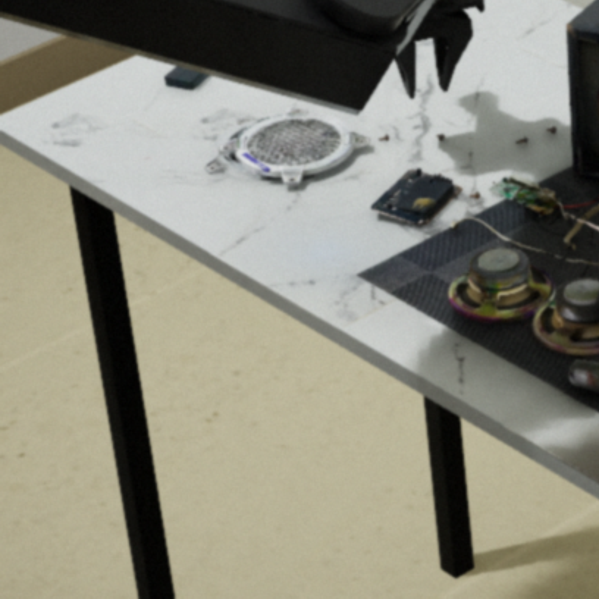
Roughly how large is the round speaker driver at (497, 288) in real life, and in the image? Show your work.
Physical span ≈ 6.9 cm
Endpoints: (469, 264), (529, 316)
Apparent span = √((529 - 469)² + (316 - 264)²) = 79 px
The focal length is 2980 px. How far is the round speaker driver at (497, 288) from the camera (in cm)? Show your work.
Depth = focal length × physical span / apparent span = 2980 × 6.9 / 79 = 260.3 cm
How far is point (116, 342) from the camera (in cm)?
300.6
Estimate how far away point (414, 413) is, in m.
3.79
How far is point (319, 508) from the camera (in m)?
3.63
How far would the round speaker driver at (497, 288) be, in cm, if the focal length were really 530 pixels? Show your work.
Depth = focal length × physical span / apparent span = 530 × 6.9 / 79 = 46.3 cm
